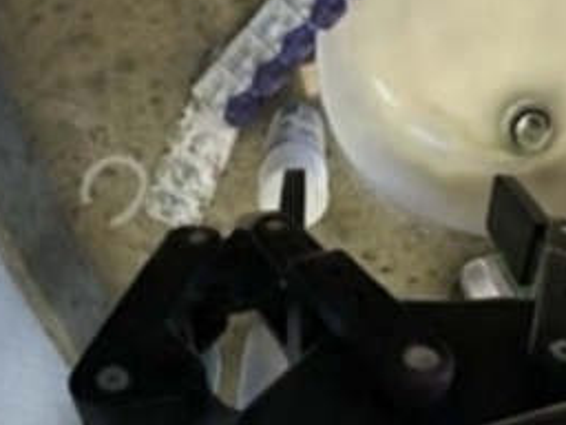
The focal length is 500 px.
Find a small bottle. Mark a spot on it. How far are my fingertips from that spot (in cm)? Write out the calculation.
Where the fingertips would meet: pixel (397, 191), depth ≈ 17.2 cm
Small bottle: pixel (284, 122), depth ≈ 29.9 cm
Ahead = object depth - fingertip depth = 29.9 - 17.2 = 12.7 cm
Right of the fingertips ≈ -4.5 cm
Down from the fingertips ≈ -4.7 cm
Straight-line distance = sqrt(ahead^2 + right^2 + down^2) = sqrt(12.7^2 + (-4.5)^2 + (-4.7)^2) = 14.3 cm
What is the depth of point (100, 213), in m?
0.382
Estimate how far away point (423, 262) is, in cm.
40.0
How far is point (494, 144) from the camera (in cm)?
51.3
